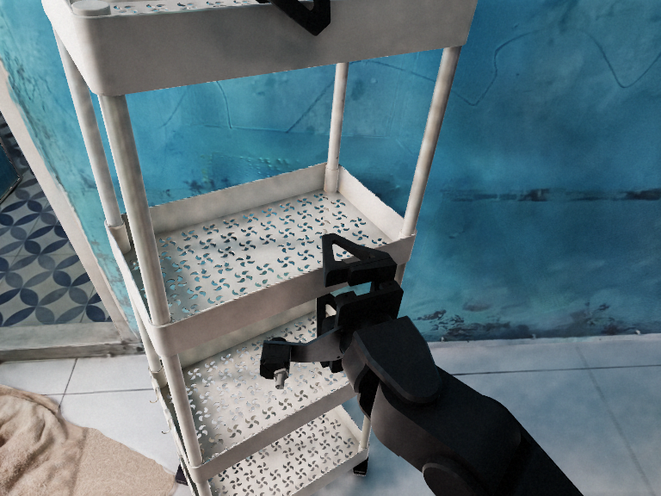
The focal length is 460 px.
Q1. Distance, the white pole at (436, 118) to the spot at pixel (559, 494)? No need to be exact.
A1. around 34 centimeters

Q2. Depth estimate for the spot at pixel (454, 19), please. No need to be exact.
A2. around 38 centimeters

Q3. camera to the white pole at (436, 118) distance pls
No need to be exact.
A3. around 45 centimeters

